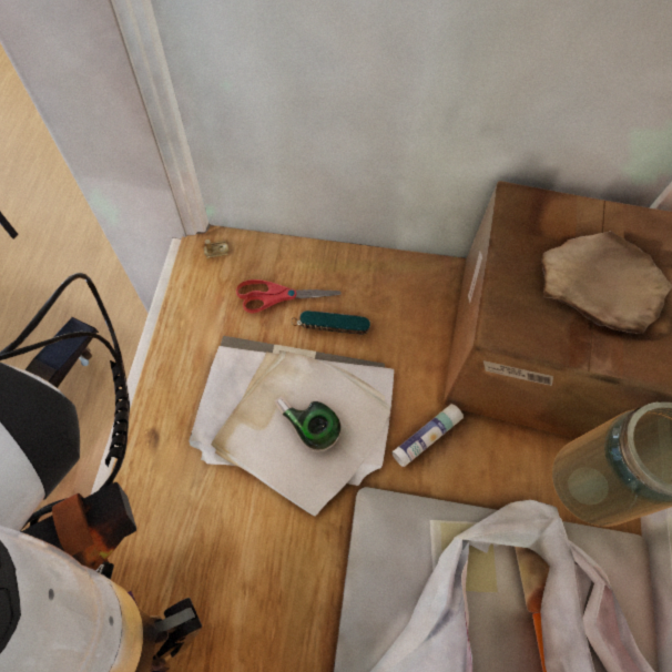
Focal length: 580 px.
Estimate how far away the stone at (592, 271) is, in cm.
54.3
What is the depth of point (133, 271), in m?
0.941
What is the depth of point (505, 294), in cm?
57.9
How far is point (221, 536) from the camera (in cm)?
64.4
